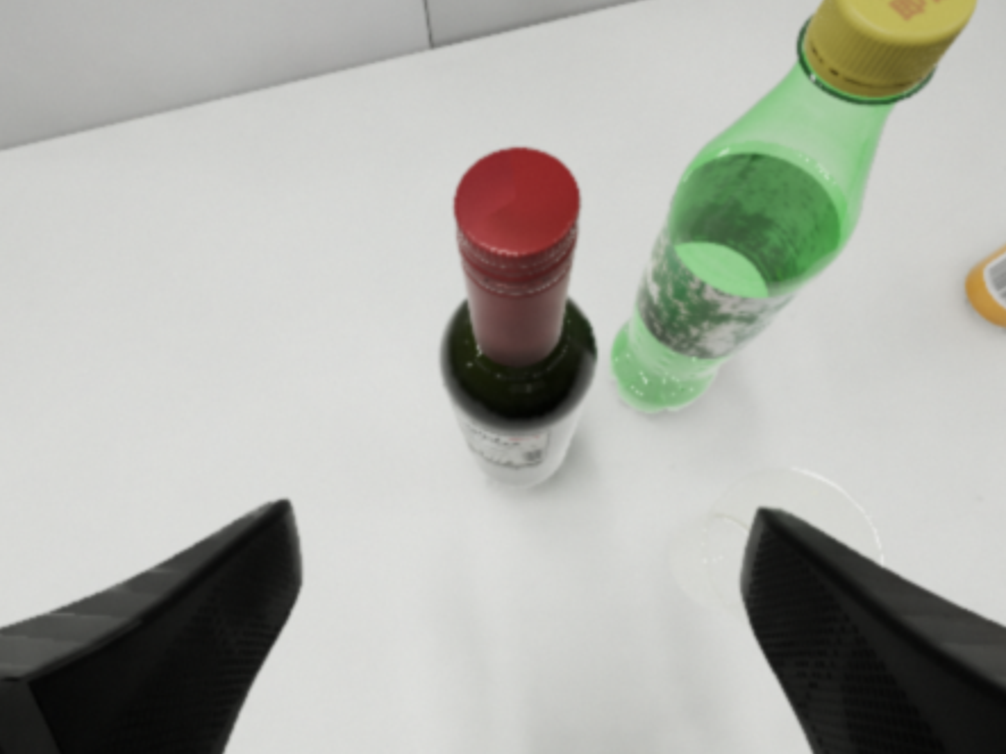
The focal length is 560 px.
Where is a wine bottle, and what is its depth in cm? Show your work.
Pixel: (532, 362)
Edge pixels: (449, 317), (588, 317)
Size in pixels = 588 - 449 = 139 px
Actual size ≈ 5.0 cm
Distance = focal length * actual size / size in pixels = 560 * 5.0 / 139 = 20.1 cm
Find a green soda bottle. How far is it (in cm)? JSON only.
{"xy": [795, 157], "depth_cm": 15.8}
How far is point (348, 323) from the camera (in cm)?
38.5
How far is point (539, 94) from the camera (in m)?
0.42
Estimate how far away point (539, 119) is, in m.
0.42
